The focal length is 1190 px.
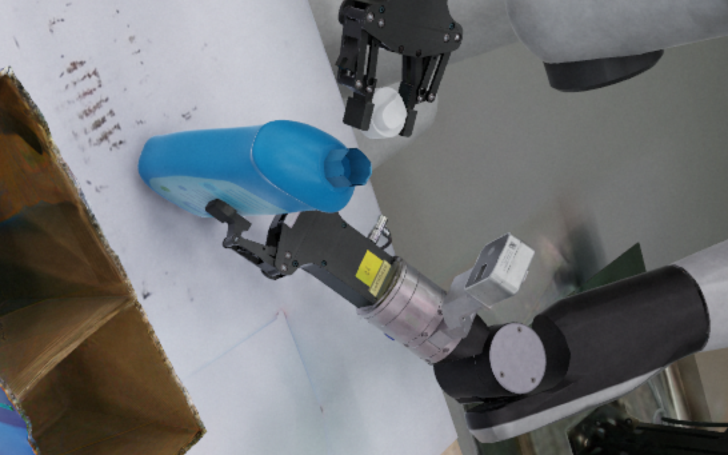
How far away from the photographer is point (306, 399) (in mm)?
1014

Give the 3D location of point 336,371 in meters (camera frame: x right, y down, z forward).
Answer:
(-0.024, 0.126, 1.039)

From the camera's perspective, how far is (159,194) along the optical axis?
904 millimetres

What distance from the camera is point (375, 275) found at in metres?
0.93

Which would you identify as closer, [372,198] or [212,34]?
[212,34]

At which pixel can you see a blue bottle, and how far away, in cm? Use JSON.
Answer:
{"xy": [248, 159], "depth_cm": 80.6}

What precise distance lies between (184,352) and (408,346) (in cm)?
17.7

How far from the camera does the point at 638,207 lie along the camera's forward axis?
2.56 metres

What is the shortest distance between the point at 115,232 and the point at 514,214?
1.46 meters

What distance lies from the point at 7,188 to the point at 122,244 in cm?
16.7

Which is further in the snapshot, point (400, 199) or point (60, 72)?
point (400, 199)

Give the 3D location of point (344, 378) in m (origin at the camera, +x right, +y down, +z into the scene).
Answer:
(-0.017, 0.133, 1.046)

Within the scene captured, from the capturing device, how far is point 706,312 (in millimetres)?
1030

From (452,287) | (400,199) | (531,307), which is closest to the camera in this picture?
(452,287)

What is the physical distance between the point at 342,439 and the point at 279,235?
24.0cm

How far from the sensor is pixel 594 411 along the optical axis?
7.802 ft

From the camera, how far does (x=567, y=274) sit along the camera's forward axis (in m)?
2.38

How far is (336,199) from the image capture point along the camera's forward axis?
2.664ft
